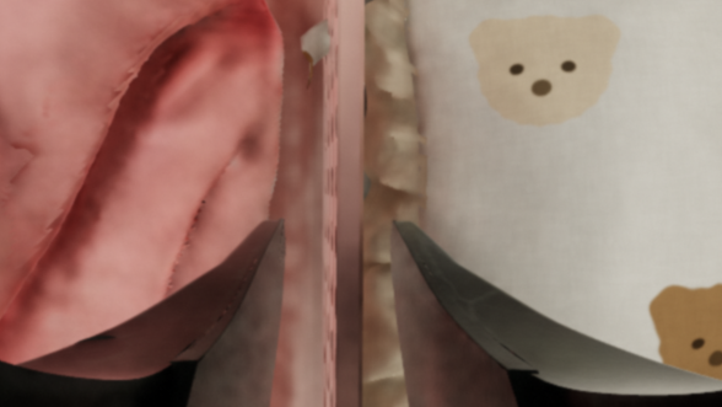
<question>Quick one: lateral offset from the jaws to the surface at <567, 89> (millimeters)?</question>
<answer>right 58 mm</answer>
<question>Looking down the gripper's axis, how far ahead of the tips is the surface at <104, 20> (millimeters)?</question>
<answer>27 mm</answer>
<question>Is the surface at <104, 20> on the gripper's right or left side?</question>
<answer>left</answer>
